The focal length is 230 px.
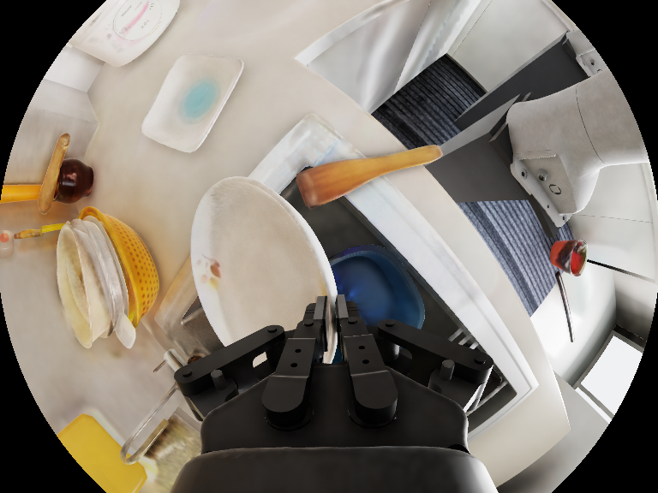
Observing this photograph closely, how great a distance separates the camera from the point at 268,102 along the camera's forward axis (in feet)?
0.909

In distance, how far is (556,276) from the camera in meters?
1.028

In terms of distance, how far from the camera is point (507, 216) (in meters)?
1.025

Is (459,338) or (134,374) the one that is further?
(459,338)

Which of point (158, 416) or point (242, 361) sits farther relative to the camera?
point (158, 416)

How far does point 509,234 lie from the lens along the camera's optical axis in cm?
104.0

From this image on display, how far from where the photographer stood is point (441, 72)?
36.46 inches

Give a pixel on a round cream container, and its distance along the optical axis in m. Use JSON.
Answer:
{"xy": [99, 316], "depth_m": 0.193}

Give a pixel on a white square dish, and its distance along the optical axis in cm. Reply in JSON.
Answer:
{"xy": [176, 123], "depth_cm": 28.1}

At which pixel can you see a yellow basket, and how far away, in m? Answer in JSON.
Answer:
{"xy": [126, 246], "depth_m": 0.249}

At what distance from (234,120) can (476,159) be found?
1.389 feet

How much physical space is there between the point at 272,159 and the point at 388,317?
0.420 meters

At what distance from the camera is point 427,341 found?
8.6cm

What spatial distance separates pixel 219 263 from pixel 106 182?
0.387 m

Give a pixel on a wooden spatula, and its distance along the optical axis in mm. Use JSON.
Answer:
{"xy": [331, 186], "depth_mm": 279}

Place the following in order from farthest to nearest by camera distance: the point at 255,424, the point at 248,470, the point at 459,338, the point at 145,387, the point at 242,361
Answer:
the point at 459,338 > the point at 145,387 > the point at 242,361 > the point at 255,424 > the point at 248,470

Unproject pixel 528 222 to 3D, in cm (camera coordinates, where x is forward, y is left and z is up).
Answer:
(101.7, -121.3, 14.3)

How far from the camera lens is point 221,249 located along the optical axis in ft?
0.830

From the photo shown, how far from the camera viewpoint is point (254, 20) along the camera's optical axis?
250 millimetres

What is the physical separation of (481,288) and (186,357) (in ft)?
1.794

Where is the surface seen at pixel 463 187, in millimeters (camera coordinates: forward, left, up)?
(481, -328, 144)
